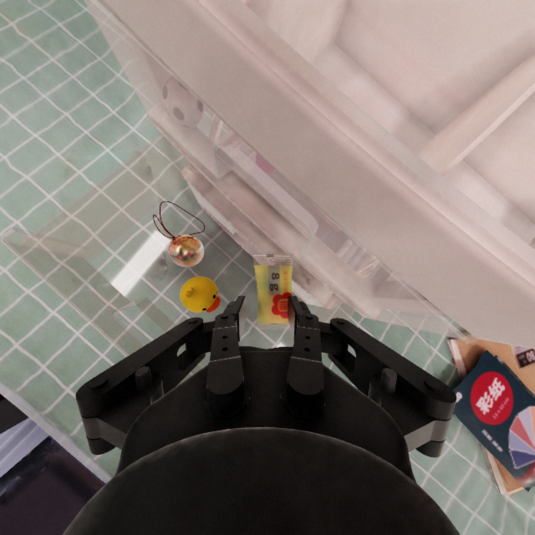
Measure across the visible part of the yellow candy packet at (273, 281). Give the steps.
Physical size ~ 7.2 cm
Endpoints: (273, 255), (273, 330)
Apparent size = 330 - 255 = 75 px
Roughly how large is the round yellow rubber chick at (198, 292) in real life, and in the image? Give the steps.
Physical size ~ 3.0 cm
Endpoints: (194, 276), (203, 311)
Apparent size = sqrt((203 - 194)**2 + (311 - 276)**2) = 36 px
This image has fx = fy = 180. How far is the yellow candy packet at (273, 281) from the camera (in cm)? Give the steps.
Distance = focal length * physical size / apparent size = 180 * 7.2 / 75 = 17.3 cm
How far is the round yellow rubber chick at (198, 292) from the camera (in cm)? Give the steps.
Distance = focal length * physical size / apparent size = 180 * 3.0 / 36 = 15.0 cm
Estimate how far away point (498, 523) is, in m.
0.24
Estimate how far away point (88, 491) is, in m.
0.31
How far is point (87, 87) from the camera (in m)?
0.26
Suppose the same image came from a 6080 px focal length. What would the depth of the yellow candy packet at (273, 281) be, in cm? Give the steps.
Distance = focal length * physical size / apparent size = 6080 * 7.2 / 75 = 583.7 cm
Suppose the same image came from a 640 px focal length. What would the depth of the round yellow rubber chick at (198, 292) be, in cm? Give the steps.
Distance = focal length * physical size / apparent size = 640 * 3.0 / 36 = 53.3 cm
